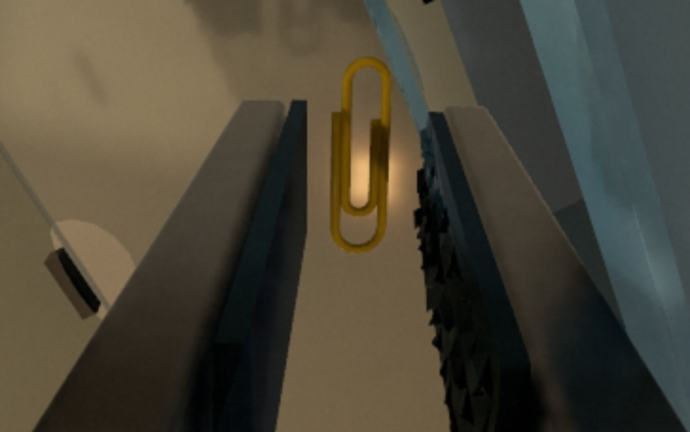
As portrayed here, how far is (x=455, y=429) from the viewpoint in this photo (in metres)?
0.058

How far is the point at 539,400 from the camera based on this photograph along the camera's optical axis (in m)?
0.041

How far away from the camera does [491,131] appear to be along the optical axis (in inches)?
3.18

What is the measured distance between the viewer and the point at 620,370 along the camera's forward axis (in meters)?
0.042

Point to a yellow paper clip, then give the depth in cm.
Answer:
(340, 148), 9.5 cm

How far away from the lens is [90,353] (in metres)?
0.042

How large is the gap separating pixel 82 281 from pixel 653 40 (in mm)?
81

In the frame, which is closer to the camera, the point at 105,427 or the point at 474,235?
the point at 105,427

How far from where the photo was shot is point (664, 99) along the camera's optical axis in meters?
0.052

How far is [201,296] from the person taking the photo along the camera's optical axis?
4.8 cm

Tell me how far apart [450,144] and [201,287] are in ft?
0.128

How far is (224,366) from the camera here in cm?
4.3

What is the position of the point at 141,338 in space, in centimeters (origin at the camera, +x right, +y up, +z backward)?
(-1.3, -0.8, -4.4)

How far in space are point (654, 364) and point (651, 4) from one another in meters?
0.028

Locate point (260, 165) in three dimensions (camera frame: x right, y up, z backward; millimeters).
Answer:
(-9, 5, -70)

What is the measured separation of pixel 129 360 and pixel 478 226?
0.032 metres
